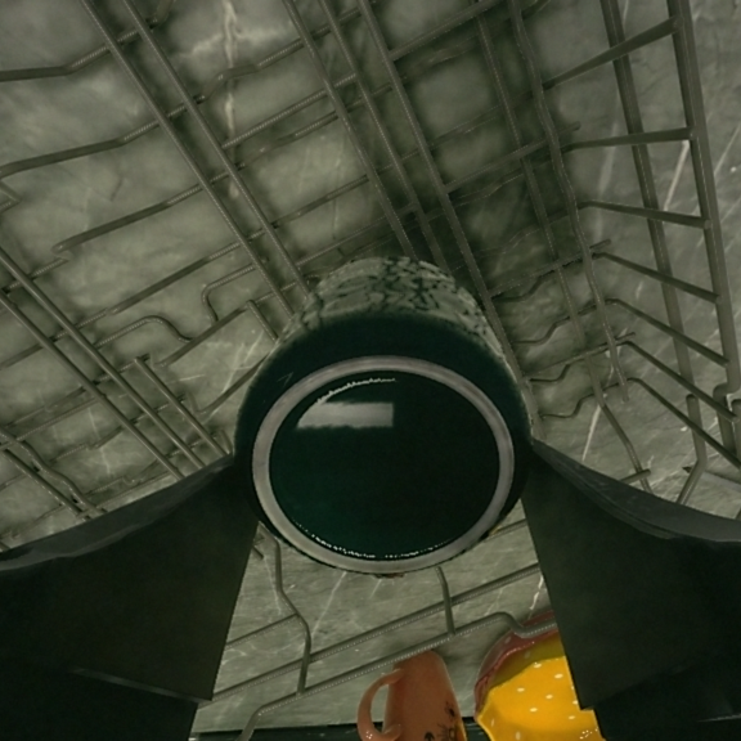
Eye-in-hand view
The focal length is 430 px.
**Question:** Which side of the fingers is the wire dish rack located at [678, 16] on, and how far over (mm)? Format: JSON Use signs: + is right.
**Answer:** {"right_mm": 85}

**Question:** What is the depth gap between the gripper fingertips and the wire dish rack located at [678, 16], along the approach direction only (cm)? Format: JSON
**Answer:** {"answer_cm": 6.4}

